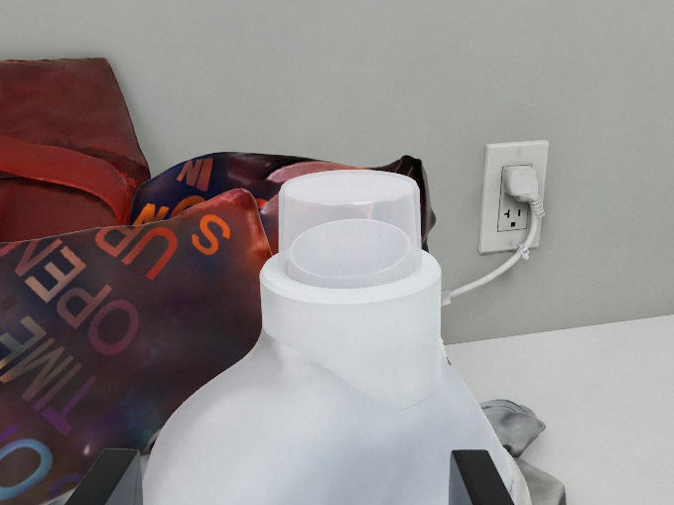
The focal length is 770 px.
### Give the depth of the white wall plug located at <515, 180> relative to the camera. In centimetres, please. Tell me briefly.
Roughly 77.1 centimetres.

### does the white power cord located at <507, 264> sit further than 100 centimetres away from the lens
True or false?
false

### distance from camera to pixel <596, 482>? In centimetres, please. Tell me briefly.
Looks like 59.8 centimetres.

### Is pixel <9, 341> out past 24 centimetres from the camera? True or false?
true

